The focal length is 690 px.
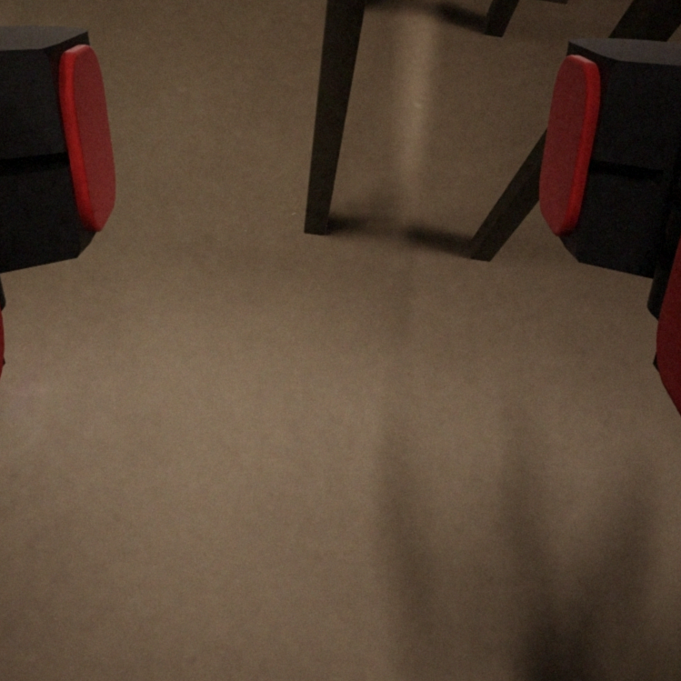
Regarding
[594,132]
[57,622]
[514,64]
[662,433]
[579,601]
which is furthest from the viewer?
[514,64]

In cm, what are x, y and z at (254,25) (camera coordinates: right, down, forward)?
(-11.8, -43.1, 94.3)

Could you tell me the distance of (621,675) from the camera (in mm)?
762

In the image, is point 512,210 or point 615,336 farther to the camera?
point 615,336

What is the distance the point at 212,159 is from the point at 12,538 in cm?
50.3

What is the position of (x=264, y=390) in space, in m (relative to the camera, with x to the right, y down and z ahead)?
(-0.090, 0.059, 0.810)

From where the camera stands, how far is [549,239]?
2.947 feet

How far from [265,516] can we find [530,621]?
12.48 inches

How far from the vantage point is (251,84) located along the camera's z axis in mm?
918

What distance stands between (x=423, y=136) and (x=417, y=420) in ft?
1.25

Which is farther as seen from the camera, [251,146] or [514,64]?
[514,64]

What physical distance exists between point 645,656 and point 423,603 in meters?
0.26

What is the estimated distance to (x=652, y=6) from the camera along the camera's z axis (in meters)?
0.46

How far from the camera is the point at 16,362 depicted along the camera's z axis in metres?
0.79

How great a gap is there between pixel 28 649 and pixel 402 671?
39.1 centimetres

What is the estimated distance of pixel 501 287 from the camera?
873mm

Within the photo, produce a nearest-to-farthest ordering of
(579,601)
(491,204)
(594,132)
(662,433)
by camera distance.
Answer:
1. (594,132)
2. (579,601)
3. (662,433)
4. (491,204)

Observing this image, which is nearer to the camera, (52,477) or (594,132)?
(594,132)

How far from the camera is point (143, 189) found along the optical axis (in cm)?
86.4

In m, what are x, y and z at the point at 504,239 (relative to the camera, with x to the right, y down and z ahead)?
(0.194, -0.120, 0.816)

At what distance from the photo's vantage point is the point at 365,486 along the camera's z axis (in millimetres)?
791

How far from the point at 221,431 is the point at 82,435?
0.15m

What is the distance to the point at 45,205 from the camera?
0.13 m
